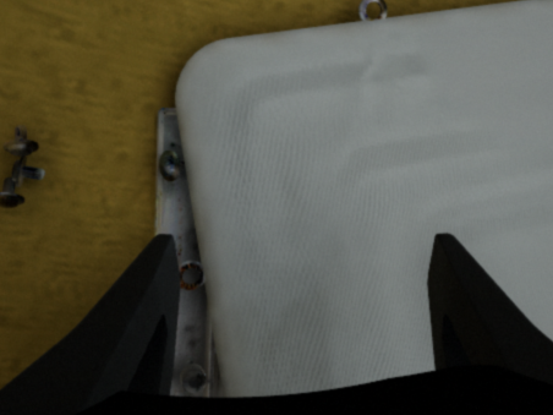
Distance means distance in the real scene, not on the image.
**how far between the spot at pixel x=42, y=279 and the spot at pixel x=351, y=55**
8.4 cm

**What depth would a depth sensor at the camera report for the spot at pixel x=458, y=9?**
15.9 cm

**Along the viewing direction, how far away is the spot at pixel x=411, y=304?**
16.9 cm

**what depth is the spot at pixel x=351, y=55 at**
15.2 cm

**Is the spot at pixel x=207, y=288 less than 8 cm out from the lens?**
No

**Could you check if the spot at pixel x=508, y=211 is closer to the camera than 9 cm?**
No

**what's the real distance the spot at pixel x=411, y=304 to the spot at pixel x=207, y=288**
5.1 cm

